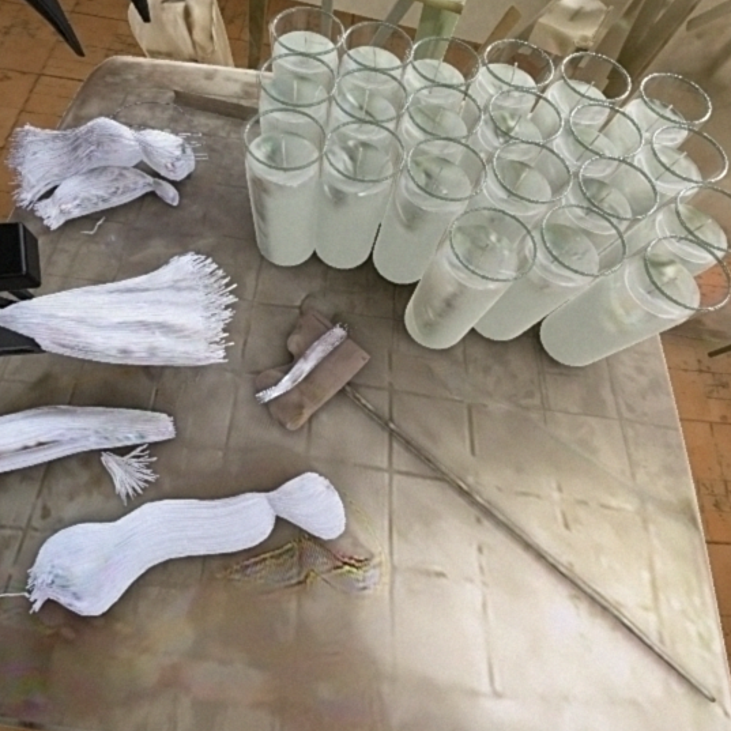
The z-distance from the camera to the white candle at [415, 226] is 381 mm.
Ranking the spot at pixel [208, 287] and the spot at pixel [18, 283] by depth, the farther comes out as the spot at pixel [208, 287].
Of the spot at pixel [293, 486] and the spot at pixel [172, 164], the one nearer the lens is the spot at pixel [293, 486].
Along the camera's viewing axis, the spot at pixel [305, 238] is 422 mm out.
Measured in 3D, the distance from the white candle at [415, 226] to the spot at pixel [256, 199] is 167 mm.
Measured from the camera, the spot at pixel [718, 242] is 416 mm away.
